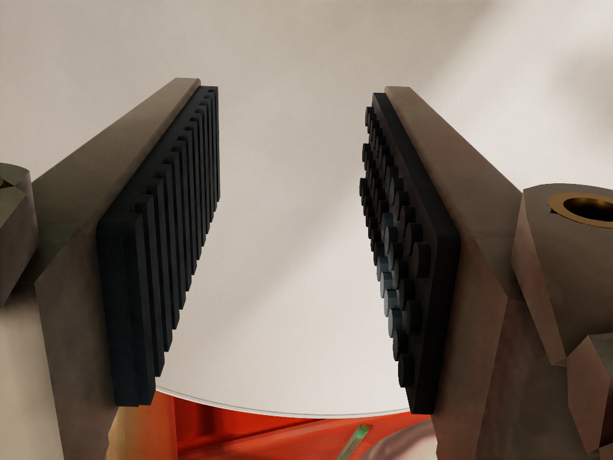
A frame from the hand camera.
Operator: Which object, the thin green stick near (359, 431) or the point at (468, 250), has more distance to the camera? Reply in plain English.
Robot: The thin green stick near (359, 431) is the more distant one.
Operator: camera to the point at (36, 366) distance pls
(Unit: cm) Reply in plain English.
Robot: Roughly 4.1 centimetres.
Operator: Guess how far the point at (39, 145) is from the lens. (Unit: cm) Reply in plain English.
Robot: 14.0 centimetres or so.
Operator: Could you figure out which of the point at (201, 94) and the point at (467, 122) is farther away? Reply in plain English.
Robot: The farther one is the point at (467, 122).
Operator: Is it the point at (208, 135) or the point at (100, 230) that's closer to the camera? Reply in plain English.
Robot: The point at (100, 230) is nearer.
